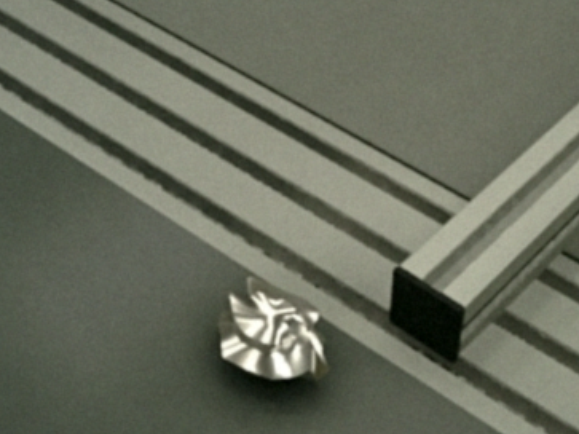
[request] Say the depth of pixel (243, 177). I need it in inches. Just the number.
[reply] 19.5
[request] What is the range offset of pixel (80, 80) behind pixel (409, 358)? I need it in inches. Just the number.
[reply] 4.4
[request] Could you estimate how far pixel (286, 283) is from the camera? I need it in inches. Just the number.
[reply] 17.8
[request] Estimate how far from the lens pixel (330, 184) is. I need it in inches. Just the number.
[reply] 19.4
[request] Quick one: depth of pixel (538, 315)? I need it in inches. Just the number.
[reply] 17.4
